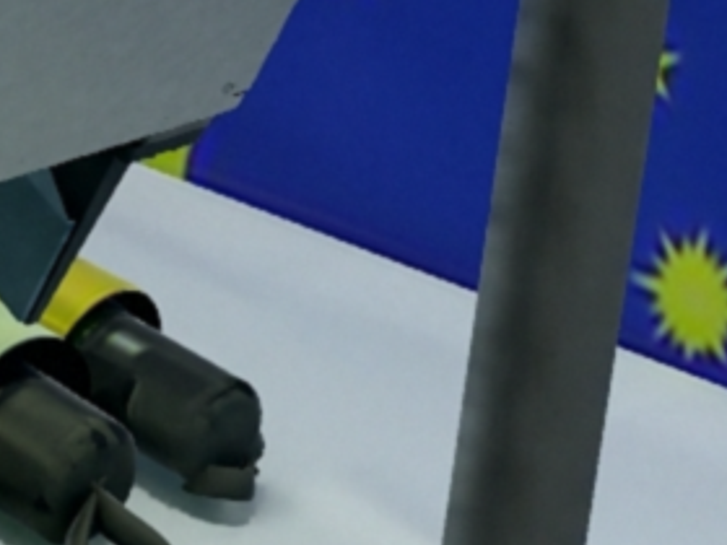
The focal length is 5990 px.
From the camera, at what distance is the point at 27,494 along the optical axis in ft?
5.484

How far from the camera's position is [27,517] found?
5.499ft

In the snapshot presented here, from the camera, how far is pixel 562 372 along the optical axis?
2.940 ft

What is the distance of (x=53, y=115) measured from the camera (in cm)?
146.4

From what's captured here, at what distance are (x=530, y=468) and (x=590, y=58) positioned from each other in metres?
0.067

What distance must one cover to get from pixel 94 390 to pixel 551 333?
0.846m

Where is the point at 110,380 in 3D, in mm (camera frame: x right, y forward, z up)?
(-73, 1728, -31)

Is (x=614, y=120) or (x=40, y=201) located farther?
(x=40, y=201)

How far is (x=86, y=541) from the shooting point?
5.462 feet

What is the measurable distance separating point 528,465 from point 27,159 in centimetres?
58.3

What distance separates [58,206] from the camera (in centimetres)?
153.5

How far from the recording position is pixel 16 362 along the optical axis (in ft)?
5.592

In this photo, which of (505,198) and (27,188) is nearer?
(505,198)

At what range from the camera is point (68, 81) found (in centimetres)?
145.6

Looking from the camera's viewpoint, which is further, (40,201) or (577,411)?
(40,201)

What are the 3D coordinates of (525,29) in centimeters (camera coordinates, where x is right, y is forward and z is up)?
(2.4, 88.1, 3.6)
